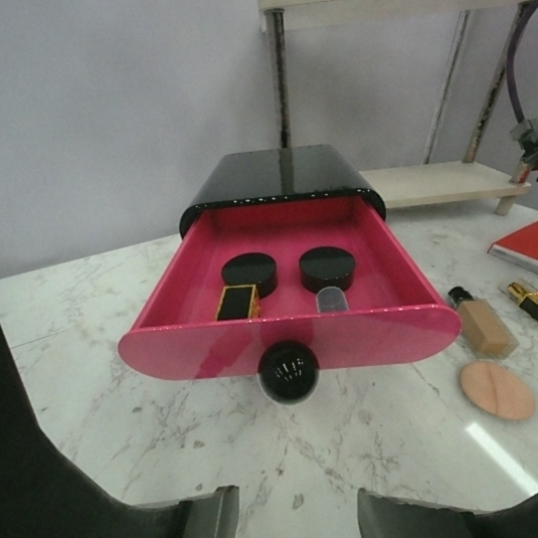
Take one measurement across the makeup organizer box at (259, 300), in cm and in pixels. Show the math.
True size ~ 20.5 cm
Endpoints: (146, 375), (386, 218)
Size in pixels = sqrt((386 - 146)**2 + (375 - 218)**2) = 287 px
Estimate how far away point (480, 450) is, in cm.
21.1
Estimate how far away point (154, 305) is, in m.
0.148
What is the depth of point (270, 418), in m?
0.245
